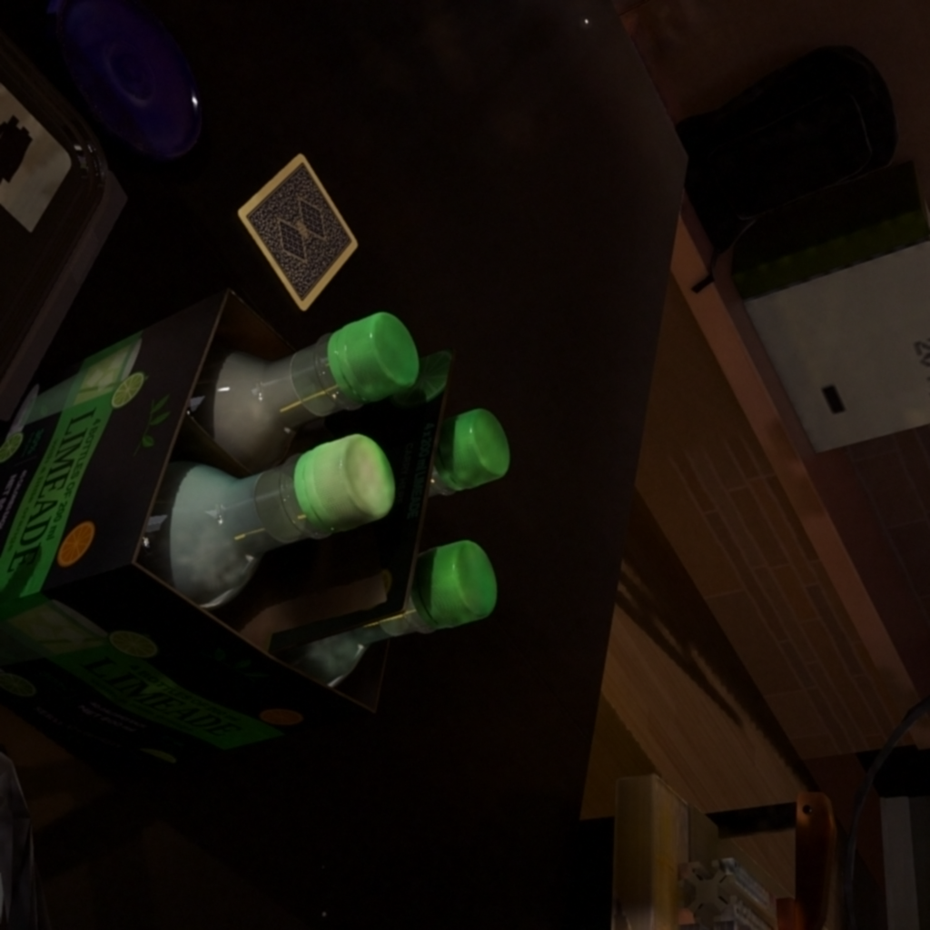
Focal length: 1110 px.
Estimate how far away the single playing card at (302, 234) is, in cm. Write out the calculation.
True span: about 6.3 cm
Endpoints: (268, 182), (331, 277)
Span in pixels = sqrt((331 - 268)^2 + (277 - 182)^2) = 114 px
Depth = focal length * true span / span in pixels = 1110 * 6.3 / 114 = 61.3 cm
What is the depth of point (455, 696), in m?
0.624
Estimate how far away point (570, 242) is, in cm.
97.6
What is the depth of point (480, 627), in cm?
66.8
